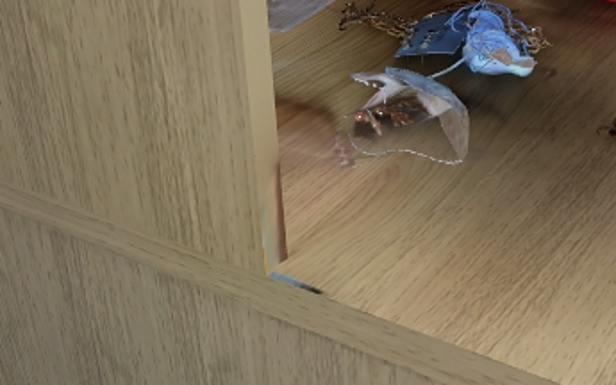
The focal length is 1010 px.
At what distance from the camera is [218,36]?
0.44 meters

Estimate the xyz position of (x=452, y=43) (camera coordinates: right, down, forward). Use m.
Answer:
(0.098, -0.101, 0.686)

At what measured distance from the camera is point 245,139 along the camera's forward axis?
46.4cm

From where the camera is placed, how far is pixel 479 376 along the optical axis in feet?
1.47

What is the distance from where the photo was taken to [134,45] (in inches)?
18.79

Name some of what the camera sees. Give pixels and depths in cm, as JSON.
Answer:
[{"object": "earring card", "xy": [415, 41], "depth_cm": 70.6}]

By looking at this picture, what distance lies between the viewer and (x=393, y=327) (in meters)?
0.47

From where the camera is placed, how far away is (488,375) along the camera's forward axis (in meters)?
0.44

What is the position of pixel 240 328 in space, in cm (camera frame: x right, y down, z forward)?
(-3.6, 7.3, 53.7)

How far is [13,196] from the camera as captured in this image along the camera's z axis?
602mm

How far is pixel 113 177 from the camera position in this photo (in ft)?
1.76
